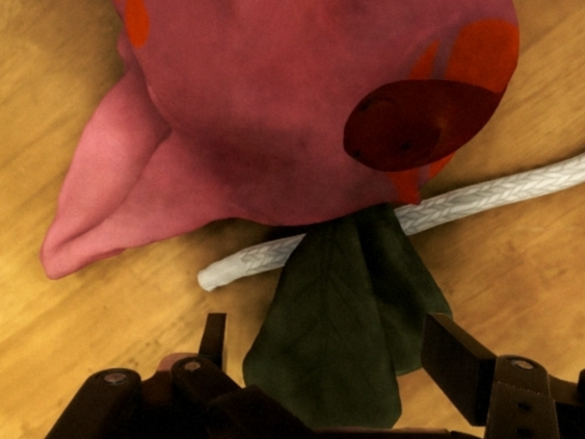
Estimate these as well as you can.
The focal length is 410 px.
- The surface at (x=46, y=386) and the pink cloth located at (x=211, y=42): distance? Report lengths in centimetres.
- 20.0 cm
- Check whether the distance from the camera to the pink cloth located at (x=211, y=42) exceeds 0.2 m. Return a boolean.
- false
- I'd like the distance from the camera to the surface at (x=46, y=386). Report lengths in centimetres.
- 20.9 cm
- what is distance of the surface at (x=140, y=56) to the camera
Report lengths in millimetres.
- 129 mm
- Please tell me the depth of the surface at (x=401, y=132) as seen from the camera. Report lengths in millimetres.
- 135 mm
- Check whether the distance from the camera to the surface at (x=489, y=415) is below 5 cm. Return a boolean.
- false
